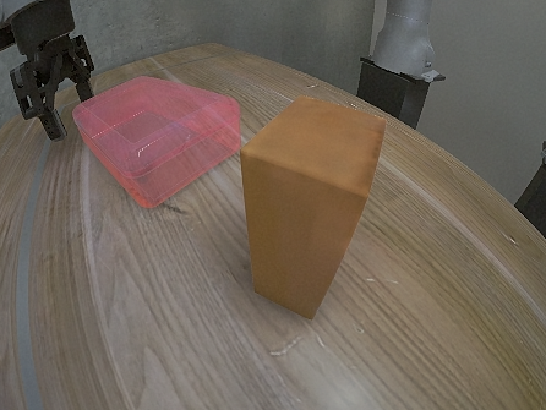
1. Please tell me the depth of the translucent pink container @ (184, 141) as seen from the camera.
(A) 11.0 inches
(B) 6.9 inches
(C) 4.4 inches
B
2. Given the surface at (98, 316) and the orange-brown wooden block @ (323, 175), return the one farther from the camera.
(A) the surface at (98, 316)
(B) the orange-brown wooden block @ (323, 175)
A
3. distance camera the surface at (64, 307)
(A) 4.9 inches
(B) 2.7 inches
A
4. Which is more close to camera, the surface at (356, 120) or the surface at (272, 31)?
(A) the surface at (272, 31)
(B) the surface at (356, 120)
B
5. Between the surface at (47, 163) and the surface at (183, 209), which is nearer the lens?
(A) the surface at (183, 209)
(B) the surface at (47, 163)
A
